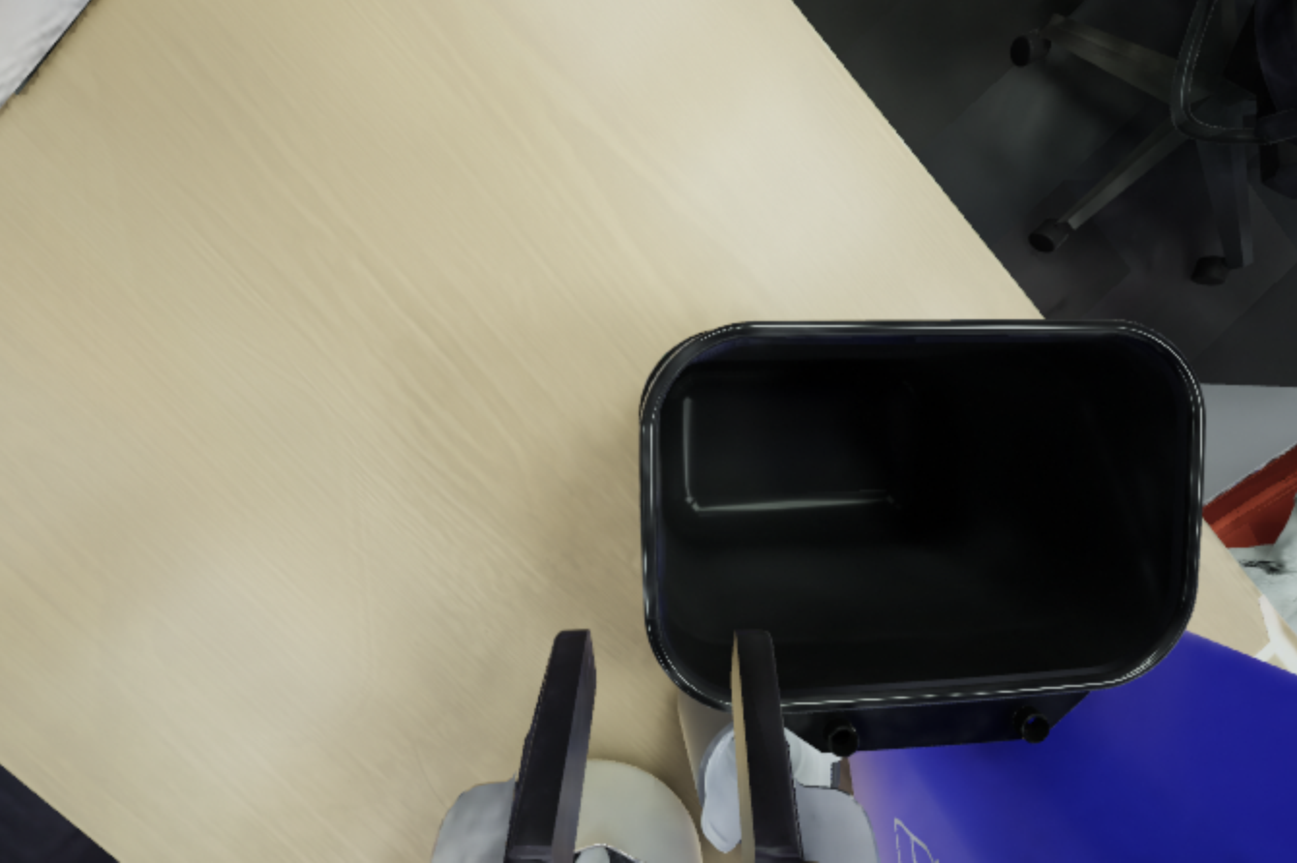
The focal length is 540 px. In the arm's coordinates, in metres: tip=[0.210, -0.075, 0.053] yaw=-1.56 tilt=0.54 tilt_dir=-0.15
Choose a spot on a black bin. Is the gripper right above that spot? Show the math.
Black bin: pixel (930, 502)
Where the gripper would land: (653, 561)
Gap right in the image ≈ 0.175 m
Gap up in the image ≈ -0.022 m (measured parallel to the ground, though from here the point appears above the landing spot)
Image right, in the arm's axes = (cos(yaw), sin(yaw)) = (cos(-1.56), sin(-1.56)) = (0.011, -1.000)
Image up, in the arm's axes = (-sin(yaw), cos(yaw)) = (1.000, 0.011)
Move = gap right * image right + gap up * image up = 0.175 * (0.011, -1.000) + (-0.022) * (1.000, 0.011) = (-0.020, -0.175) m
Goal = tip + move = (0.210, -0.075) + (-0.020, -0.175) = (0.190, -0.250) m
Distance to move = sqrt((-0.020)^2 + (-0.175)^2) = 0.176 m
Lined up (within 0.02 m)? 0.176 >= 0.02, so no
